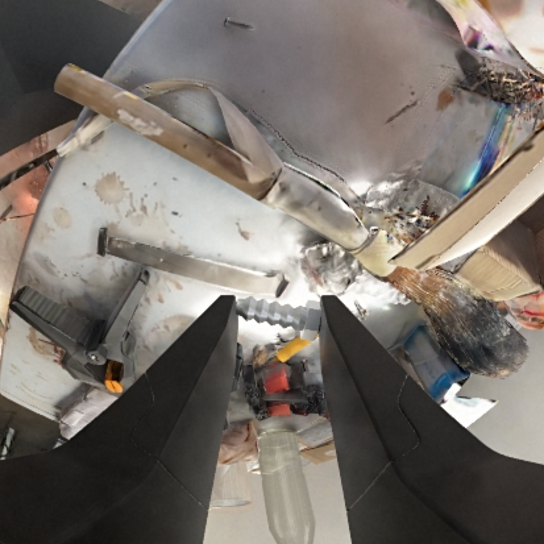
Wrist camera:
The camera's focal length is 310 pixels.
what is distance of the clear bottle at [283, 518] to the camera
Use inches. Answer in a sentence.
In this image, the depth of the clear bottle at [283, 518] is roughly 12.5 inches.
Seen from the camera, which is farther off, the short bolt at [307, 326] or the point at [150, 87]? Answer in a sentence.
Out of the short bolt at [307, 326] and the point at [150, 87], the one further from the camera is the point at [150, 87].
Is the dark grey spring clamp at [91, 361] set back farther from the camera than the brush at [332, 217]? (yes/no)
yes
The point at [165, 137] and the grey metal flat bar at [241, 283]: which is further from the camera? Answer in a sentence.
Between the point at [165, 137] and the grey metal flat bar at [241, 283], the greater distance from the camera belongs to the grey metal flat bar at [241, 283].
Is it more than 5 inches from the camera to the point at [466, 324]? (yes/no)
yes
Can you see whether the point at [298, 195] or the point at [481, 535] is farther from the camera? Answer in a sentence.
Measured from the camera, the farther of the point at [298, 195] and the point at [481, 535] is the point at [298, 195].
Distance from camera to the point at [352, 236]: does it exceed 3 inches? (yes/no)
yes
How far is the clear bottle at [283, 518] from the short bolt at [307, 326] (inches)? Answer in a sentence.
The distance of the clear bottle at [283, 518] from the short bolt at [307, 326] is about 15.5 inches.
